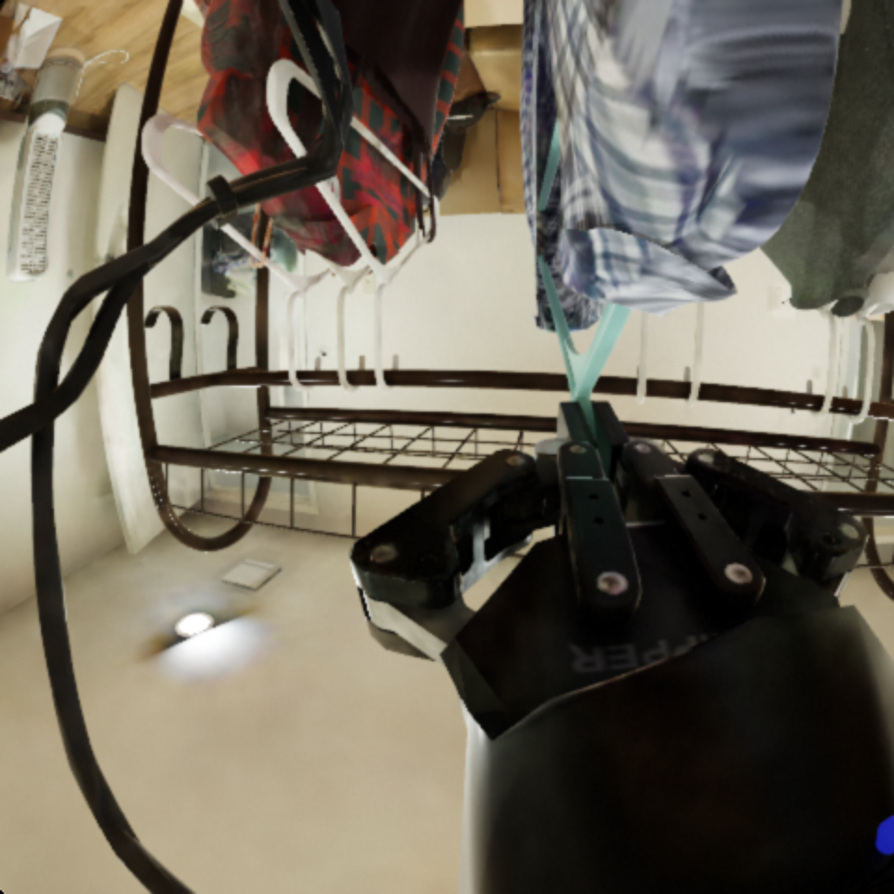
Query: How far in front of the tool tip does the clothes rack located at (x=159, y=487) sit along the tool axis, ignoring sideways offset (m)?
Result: ~0.156 meters
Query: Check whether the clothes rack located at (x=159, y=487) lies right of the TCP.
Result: No
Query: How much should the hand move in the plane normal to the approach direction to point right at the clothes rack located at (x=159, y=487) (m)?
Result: Left: 0.377 meters and down: 0.142 meters
